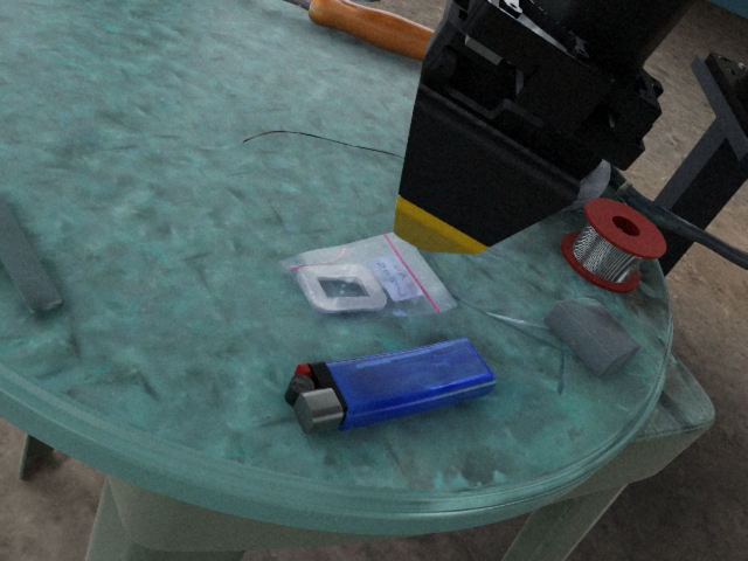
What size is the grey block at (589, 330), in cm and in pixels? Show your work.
Real size ≈ 3.9 cm
Endpoints: (561, 300), (623, 365)
Size in the image = √((623 − 561)² + (365 − 300)²) = 90 px
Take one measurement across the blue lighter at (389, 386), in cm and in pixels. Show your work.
Real size ≈ 2.5 cm
Endpoints: (384, 353), (395, 419)
Size in the image = √((395 − 384)² + (419 − 353)²) = 67 px
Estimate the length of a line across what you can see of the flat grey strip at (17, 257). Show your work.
Real size ≈ 1.1 cm
Endpoints: (4, 266), (32, 249)
Size in the image = √((32 − 4)² + (266 − 249)²) = 33 px
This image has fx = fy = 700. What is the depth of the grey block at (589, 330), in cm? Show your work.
Depth = focal length × real size / size in the image = 700 × 3.9 / 90 = 30.3 cm
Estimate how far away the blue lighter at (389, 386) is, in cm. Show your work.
Depth = focal length × real size / size in the image = 700 × 2.5 / 67 = 26.1 cm
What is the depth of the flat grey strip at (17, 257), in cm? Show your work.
Depth = focal length × real size / size in the image = 700 × 1.1 / 33 = 23.3 cm
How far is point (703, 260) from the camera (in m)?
1.477
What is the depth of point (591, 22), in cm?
19.6
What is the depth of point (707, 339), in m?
1.256
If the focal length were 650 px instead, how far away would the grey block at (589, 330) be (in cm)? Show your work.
Depth = focal length × real size / size in the image = 650 × 3.9 / 90 = 28.2 cm
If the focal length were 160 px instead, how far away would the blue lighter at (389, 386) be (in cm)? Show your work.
Depth = focal length × real size / size in the image = 160 × 2.5 / 67 = 6.0 cm
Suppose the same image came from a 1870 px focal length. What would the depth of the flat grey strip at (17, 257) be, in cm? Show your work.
Depth = focal length × real size / size in the image = 1870 × 1.1 / 33 = 62.3 cm
